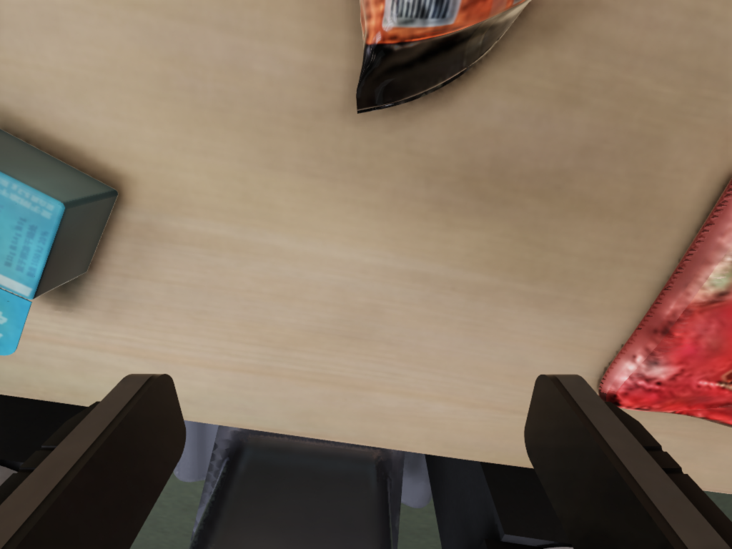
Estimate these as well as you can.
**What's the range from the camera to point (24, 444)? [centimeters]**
29 centimeters.

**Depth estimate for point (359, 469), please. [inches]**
17 inches.

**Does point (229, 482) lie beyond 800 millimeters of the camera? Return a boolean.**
False

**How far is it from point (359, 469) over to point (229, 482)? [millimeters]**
151 millimeters.

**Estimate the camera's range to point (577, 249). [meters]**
0.21 meters.

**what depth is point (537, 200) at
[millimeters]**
196 millimeters.

